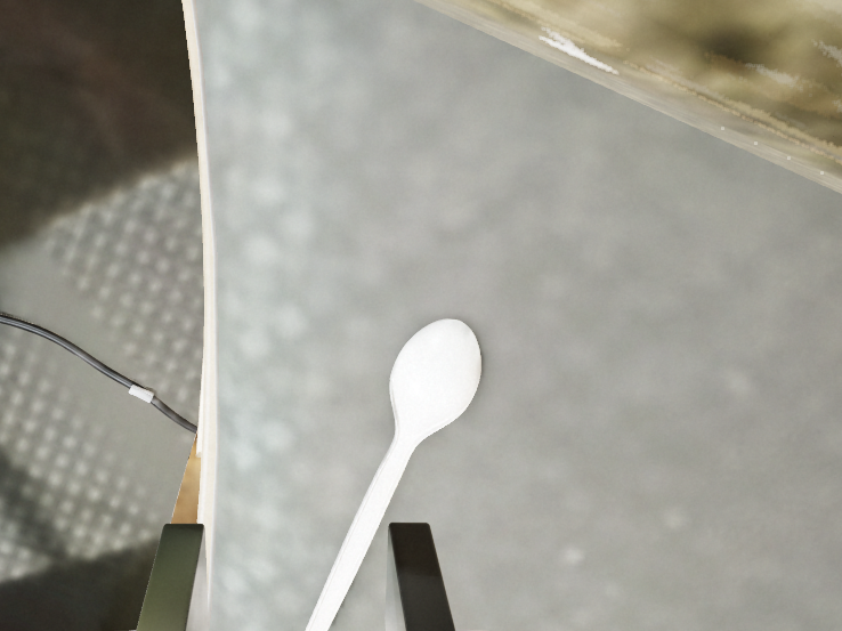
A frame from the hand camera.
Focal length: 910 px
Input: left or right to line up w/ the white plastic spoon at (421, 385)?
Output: Right
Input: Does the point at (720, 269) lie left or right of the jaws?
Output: Right
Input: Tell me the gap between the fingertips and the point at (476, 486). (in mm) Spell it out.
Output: Two hundred fifty-five millimetres
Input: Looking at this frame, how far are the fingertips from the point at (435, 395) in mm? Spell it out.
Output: Two hundred twenty-seven millimetres
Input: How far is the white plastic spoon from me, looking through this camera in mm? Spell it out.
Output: Three hundred eighty millimetres
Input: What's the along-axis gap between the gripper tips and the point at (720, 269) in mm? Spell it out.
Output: Two hundred thirty-one millimetres
